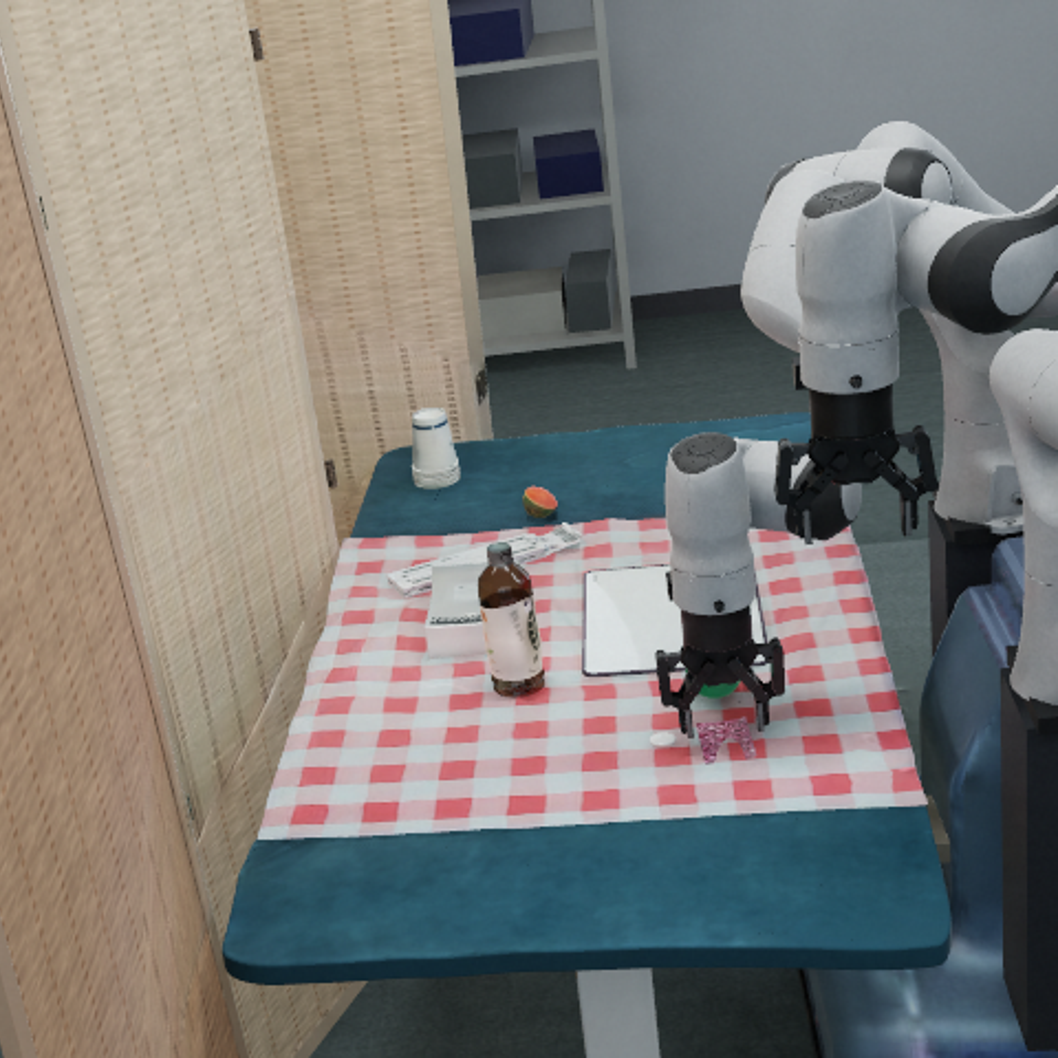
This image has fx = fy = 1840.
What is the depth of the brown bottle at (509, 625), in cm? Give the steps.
Physical size ≈ 16.6 cm
Opposite edges: (500, 566), (521, 696)
Size in the image = √((521 - 500)² + (696 - 566)²) = 132 px
Depth = focal length · physical size / size in the image = 1840 · 16.6 / 132 = 231.4 cm
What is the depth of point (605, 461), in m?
2.885
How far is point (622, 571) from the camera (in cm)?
249.5
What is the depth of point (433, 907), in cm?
184.9
